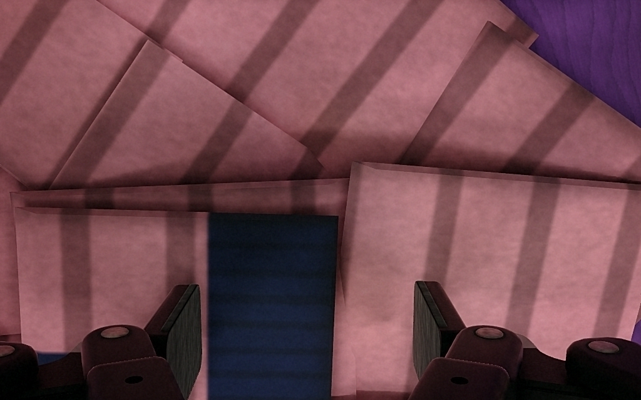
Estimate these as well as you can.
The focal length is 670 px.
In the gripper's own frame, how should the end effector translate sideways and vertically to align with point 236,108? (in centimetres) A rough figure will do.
Move 2 centimetres left and 5 centimetres up.
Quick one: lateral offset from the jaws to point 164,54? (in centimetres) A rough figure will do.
Left: 4 centimetres.
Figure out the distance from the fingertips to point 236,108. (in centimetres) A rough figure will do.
6 centimetres.
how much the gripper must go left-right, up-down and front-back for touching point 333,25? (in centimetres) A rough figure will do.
Right: 1 centimetre, up: 7 centimetres, forward: 2 centimetres.
